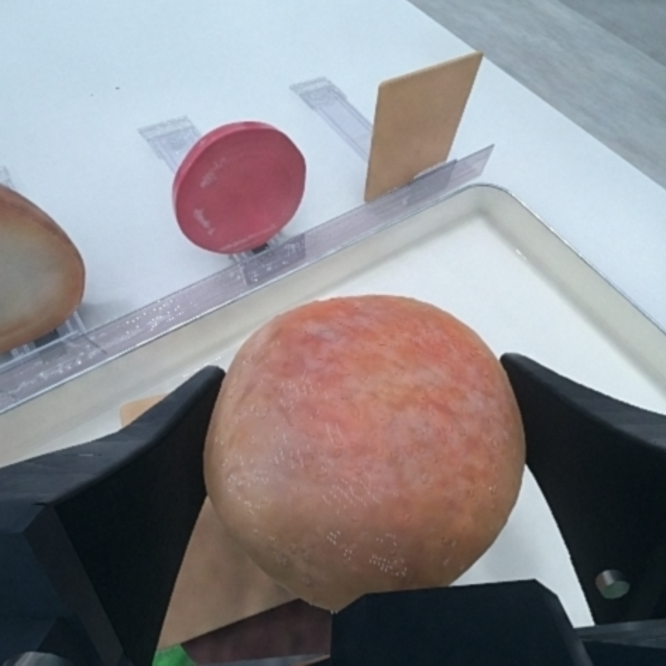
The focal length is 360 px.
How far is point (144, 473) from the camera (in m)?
0.07
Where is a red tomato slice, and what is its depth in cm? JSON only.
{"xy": [250, 198], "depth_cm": 20.6}
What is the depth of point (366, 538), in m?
0.08
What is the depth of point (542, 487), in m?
0.10
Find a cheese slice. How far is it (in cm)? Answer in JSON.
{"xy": [412, 117], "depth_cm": 23.9}
